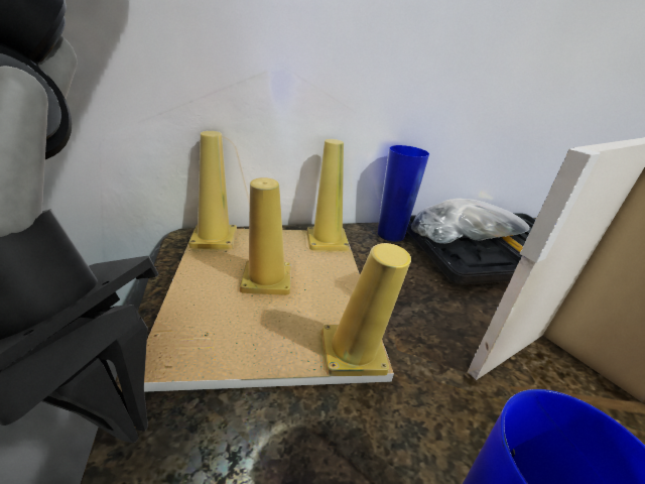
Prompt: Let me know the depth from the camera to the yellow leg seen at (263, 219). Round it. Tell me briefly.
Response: 35 centimeters.

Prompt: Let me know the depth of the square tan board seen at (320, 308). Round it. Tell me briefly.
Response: 41 centimeters.

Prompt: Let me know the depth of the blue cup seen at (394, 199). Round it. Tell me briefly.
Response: 55 centimeters.

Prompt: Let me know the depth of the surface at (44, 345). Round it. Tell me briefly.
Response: 15 centimeters.

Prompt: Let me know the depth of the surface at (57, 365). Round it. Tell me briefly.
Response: 16 centimeters.

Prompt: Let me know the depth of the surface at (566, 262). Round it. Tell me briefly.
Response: 32 centimeters.

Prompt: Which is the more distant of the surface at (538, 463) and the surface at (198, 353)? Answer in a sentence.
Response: My answer is the surface at (198, 353).

